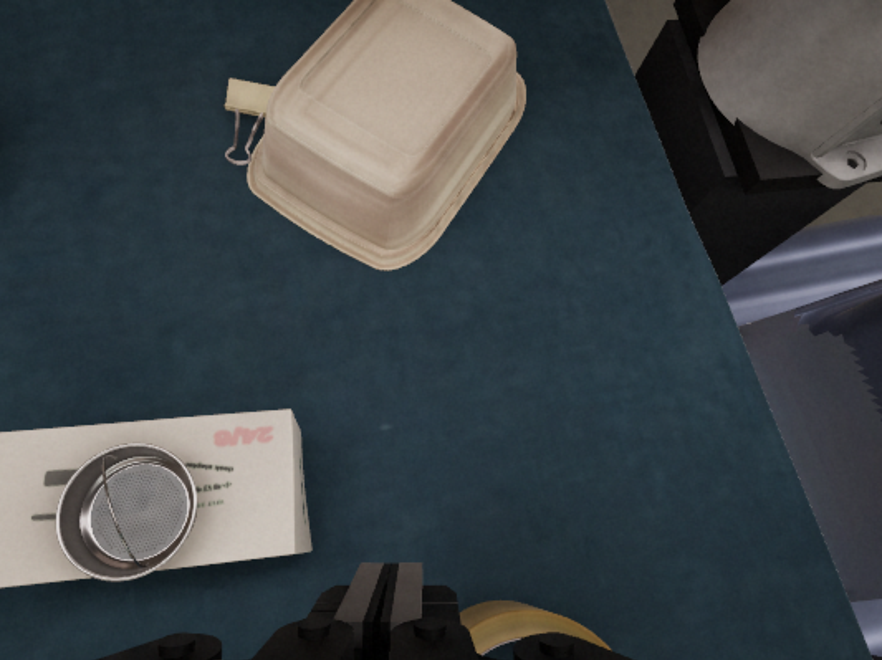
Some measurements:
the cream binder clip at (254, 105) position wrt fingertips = Left: 11 centimeters, up: 23 centimeters and forward: 23 centimeters
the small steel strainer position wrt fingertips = Left: 13 centimeters, up: 0 centimeters and forward: 12 centimeters
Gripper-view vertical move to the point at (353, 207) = Up
